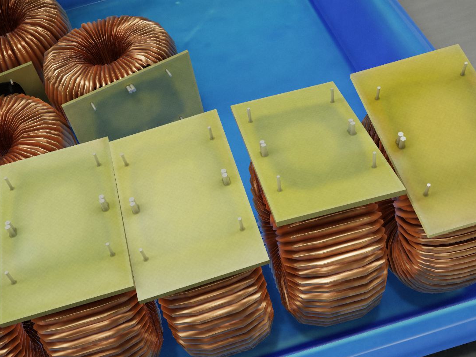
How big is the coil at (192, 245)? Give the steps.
Actual size ≈ 6.3 cm
Edge pixels: (156, 127), (227, 356)
Size in the image = sqrt((227 - 156)^2 + (356 - 127)^2) = 240 px
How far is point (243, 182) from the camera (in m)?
0.224
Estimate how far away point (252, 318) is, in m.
0.152
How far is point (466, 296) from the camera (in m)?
0.184
